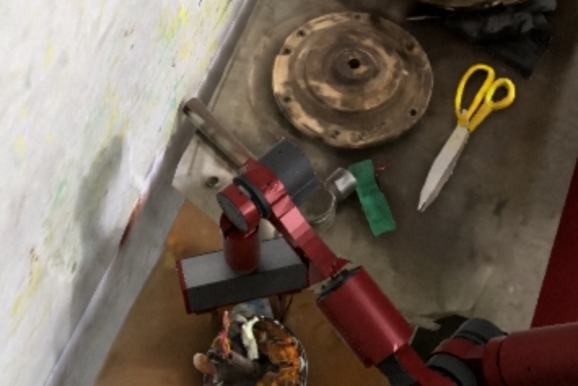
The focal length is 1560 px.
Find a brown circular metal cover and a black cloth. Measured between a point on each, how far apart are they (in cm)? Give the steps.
Brown circular metal cover: at (388, 105), depth ~ 213.9 cm
Black cloth: at (494, 38), depth ~ 221.3 cm
Offset in the image plane ~ 18.7 cm
Depth offset = 221.3 - 213.9 = 7.4 cm
Distance = sqrt(offset in the image plane**2 + depth offset**2) = sqrt(18.7**2 + 7.4**2) = 20.1 cm
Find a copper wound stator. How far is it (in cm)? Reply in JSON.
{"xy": [236, 373], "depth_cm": 196.1}
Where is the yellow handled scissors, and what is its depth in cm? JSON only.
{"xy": [450, 153], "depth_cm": 212.6}
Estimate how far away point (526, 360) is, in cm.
168.8
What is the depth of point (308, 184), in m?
1.792
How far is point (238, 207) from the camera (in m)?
1.746
